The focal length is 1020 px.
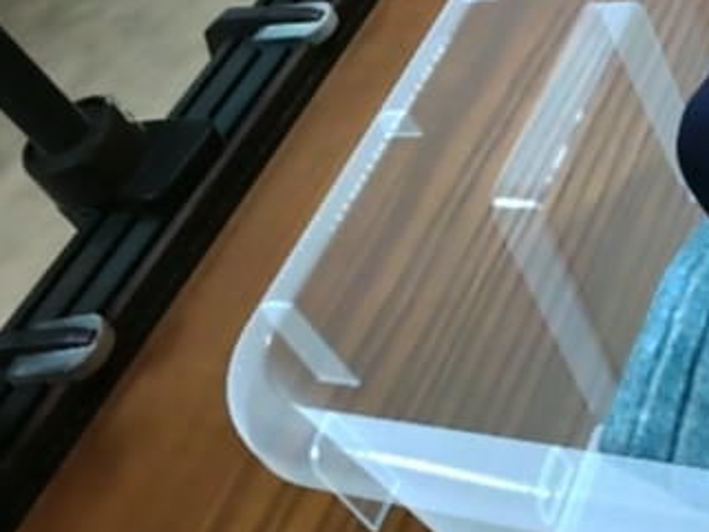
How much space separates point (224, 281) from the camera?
455 millimetres

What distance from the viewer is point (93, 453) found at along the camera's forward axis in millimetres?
418

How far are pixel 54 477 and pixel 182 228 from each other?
0.116 meters

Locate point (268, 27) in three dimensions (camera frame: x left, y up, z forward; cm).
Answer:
(4.2, 12.2, 54.0)

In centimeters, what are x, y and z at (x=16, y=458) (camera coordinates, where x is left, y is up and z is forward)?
(12.4, -7.2, 40.8)

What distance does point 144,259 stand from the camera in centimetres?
46.9

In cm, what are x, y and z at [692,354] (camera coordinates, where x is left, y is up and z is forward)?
(-8.8, -2.3, 25.6)

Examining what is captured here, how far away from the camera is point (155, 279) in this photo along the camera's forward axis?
0.454m

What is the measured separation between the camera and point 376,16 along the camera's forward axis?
551 millimetres

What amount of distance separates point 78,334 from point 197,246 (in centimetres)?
7.0

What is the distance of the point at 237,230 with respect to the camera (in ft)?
1.562

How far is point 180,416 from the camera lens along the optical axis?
411 millimetres

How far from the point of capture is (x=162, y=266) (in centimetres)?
45.7

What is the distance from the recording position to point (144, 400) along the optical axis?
42.6 cm
